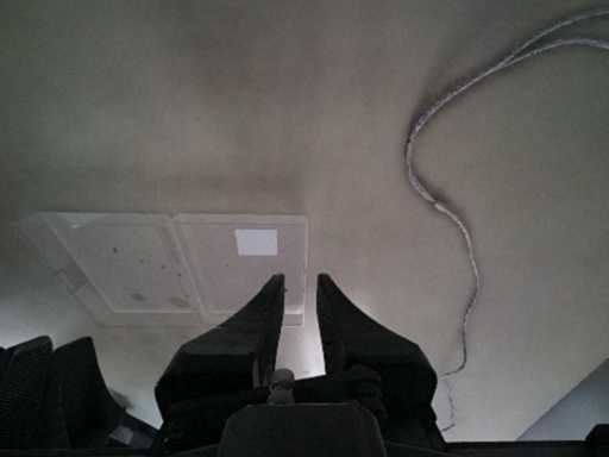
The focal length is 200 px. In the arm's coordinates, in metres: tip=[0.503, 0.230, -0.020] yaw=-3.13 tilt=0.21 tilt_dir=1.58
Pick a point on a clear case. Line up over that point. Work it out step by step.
Clear case: at (95, 268)
Going straight down, the gripper lands at: (300, 249)
Gap right in the picture ~ -0.165 m
Gap up in the picture ~ -0.020 m
Picture right, in the arm's axes = (cos(yaw), sin(yaw)) = (cos(-3.13), sin(-3.13)) = (-1.000, -0.012)
Picture up, in the arm's axes = (-sin(yaw), cos(yaw)) = (0.012, -1.000)
Move = gap right * picture right + gap up * picture up = -0.165 * (-1.000, -0.012) + (-0.020) * (0.012, -1.000) = (0.165, 0.022) m
New position = tip + move = (0.503, 0.230) + (0.165, 0.022) = (0.668, 0.252) m
Distance to move = sqrt(0.165**2 + 0.022**2) = 0.166 m
Lined up to begin with (within 0.02 m)? 0.166 >= 0.02, so no
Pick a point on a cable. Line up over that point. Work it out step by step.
Cable: at (438, 202)
Going straight down, the gripper lands at: (300, 249)
Gap right in the picture ~ 0.090 m
Gap up in the picture ~ 0.042 m
Picture right, in the arm's axes = (cos(yaw), sin(yaw)) = (cos(-3.13), sin(-3.13)) = (-1.000, -0.012)
Picture up, in the arm's axes = (-sin(yaw), cos(yaw)) = (0.012, -1.000)
Move = gap right * picture right + gap up * picture up = 0.090 * (-1.000, -0.012) + 0.042 * (0.012, -1.000) = (-0.089, -0.043) m
New position = tip + move = (0.503, 0.230) + (-0.089, -0.043) = (0.414, 0.187) m
Distance to move = sqrt((-0.089)**2 + (-0.043)**2) = 0.099 m
Lined up to begin with (within 0.02 m)? 0.099 >= 0.02, so no
